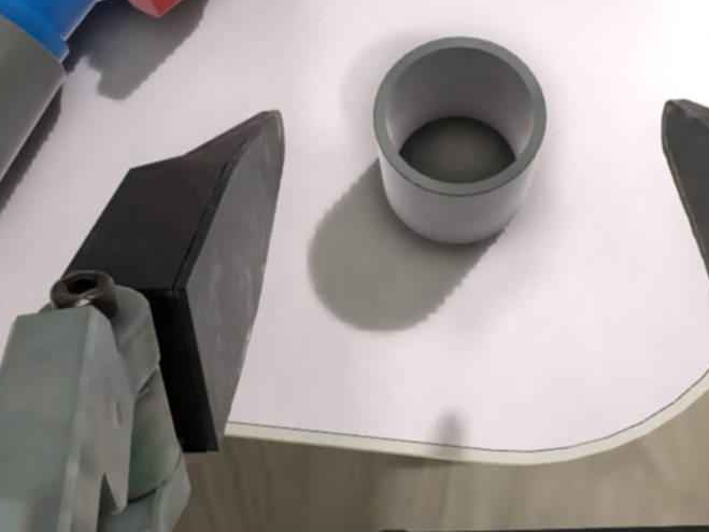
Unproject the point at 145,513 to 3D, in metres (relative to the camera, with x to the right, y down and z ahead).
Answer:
(-0.018, 0.022, 0.079)

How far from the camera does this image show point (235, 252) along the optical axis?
10.2 centimetres

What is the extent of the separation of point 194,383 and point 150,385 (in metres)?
0.010

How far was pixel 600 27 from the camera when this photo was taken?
0.206m

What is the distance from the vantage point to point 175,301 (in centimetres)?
8.3

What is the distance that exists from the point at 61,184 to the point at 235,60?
0.050 meters

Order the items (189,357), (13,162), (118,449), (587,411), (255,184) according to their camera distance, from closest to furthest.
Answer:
(118,449), (189,357), (255,184), (587,411), (13,162)

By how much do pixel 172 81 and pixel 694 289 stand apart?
129 mm

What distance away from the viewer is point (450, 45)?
172 mm

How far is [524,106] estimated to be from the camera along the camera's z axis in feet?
0.576

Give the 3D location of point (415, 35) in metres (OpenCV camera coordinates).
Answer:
(0.015, -0.055, 0.210)

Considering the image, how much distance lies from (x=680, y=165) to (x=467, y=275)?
7.6 cm

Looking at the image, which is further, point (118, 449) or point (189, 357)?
point (189, 357)

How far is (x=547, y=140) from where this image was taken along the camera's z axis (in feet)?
0.659

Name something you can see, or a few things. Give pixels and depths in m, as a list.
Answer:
- short gray sleeve [421,73]: 0.178 m

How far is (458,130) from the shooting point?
0.203 meters

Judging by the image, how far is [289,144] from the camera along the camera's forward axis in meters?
0.206
